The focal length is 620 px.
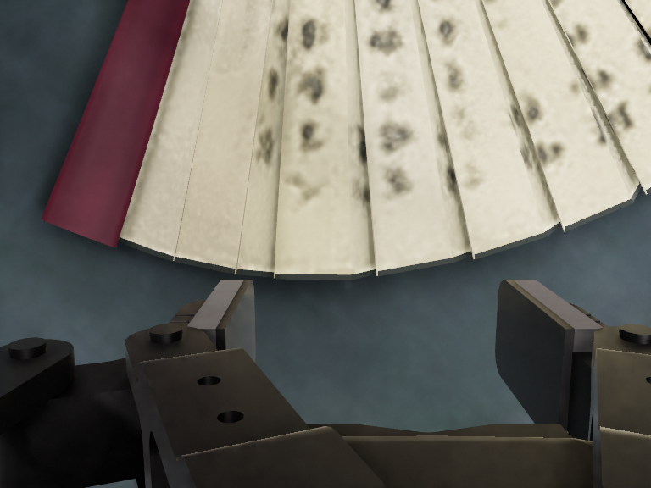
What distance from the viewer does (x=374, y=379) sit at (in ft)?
0.92

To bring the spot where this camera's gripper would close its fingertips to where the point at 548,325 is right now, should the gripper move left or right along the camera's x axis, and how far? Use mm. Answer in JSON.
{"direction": "right", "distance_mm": 28}

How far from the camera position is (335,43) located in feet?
0.81

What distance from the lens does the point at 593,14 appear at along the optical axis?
0.27 m

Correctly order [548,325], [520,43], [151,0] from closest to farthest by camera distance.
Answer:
[548,325] < [151,0] < [520,43]

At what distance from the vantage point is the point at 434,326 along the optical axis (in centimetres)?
28.2

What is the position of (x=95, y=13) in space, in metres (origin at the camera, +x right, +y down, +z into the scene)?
(-0.097, -0.097, 0.259)

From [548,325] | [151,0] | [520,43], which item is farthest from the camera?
[520,43]

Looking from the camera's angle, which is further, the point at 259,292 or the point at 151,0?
the point at 259,292

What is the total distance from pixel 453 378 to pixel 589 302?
0.07 metres

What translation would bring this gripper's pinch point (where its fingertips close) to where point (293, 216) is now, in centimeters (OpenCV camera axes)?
(-2.4, -3.0, 11.4)

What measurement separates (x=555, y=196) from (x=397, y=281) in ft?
0.26

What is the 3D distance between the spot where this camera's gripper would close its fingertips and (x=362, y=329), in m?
0.14

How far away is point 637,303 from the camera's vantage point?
295 millimetres

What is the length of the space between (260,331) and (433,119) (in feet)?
0.39

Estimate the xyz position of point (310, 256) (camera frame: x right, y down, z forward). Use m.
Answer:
(-0.006, 0.005, 0.250)

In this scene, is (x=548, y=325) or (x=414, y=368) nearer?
(x=548, y=325)

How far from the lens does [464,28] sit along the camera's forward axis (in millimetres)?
258

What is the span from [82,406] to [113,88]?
18.7cm

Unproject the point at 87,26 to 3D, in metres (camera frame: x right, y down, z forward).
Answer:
(-0.100, -0.091, 0.259)

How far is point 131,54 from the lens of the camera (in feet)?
0.80

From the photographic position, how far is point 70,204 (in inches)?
9.77

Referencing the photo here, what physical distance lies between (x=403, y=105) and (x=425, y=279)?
79 millimetres

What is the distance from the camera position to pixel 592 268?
29.2 cm

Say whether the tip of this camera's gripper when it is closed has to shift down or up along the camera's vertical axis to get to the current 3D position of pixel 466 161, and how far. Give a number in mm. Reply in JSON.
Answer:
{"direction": "up", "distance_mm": 53}

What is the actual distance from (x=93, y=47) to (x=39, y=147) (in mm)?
48
